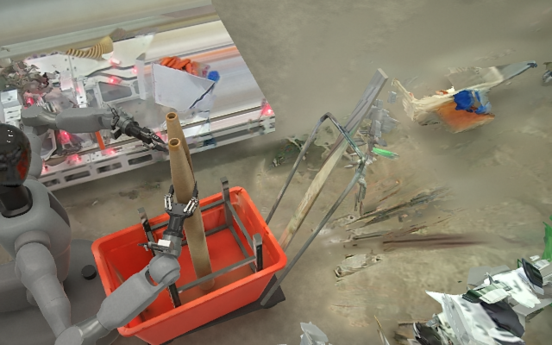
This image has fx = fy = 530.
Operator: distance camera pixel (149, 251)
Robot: approximately 8 ft
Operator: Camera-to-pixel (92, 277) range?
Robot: approximately 8 ft
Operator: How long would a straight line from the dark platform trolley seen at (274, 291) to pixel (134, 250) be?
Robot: approximately 2 ft
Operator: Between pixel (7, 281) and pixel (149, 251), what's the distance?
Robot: approximately 2 ft
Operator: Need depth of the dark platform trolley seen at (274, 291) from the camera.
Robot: approximately 8 ft
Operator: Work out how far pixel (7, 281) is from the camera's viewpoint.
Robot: approximately 7 ft
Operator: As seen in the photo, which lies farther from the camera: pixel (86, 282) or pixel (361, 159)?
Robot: pixel (86, 282)
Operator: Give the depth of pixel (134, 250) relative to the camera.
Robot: approximately 7 ft
